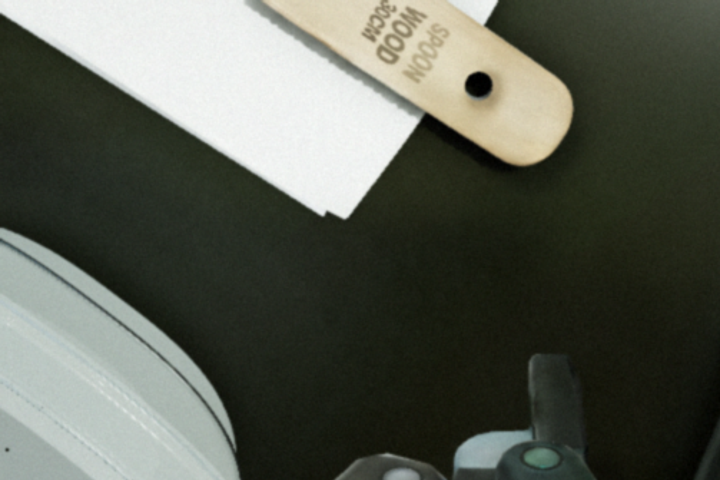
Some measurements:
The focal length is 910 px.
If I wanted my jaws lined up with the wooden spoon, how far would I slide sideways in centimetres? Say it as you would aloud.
Left by five centimetres.
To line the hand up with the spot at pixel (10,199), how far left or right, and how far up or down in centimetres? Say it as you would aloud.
Left by fifteen centimetres / up by three centimetres.
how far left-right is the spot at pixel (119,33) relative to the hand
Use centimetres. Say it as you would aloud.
Left by eleven centimetres.
